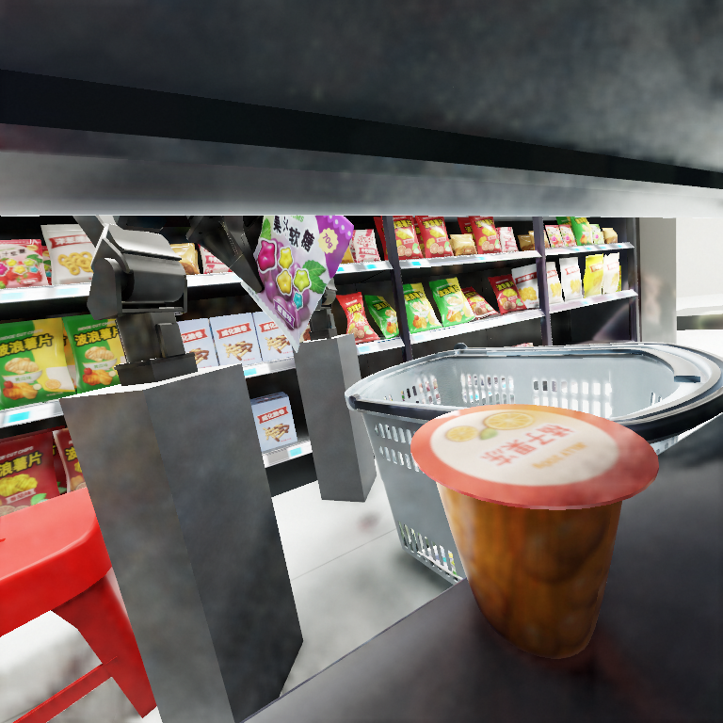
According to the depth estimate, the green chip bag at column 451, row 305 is 1.181 meters from the camera.
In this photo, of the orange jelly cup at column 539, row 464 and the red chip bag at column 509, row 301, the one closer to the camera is the orange jelly cup.
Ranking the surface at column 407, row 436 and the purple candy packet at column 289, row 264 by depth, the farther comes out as the surface at column 407, row 436.
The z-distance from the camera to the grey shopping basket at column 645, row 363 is 0.439 meters.
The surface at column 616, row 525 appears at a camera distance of 0.101 meters.
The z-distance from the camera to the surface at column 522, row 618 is 0.111 meters.
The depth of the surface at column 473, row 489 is 0.097 meters.
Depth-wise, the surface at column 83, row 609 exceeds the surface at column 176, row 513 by 0.089 meters.
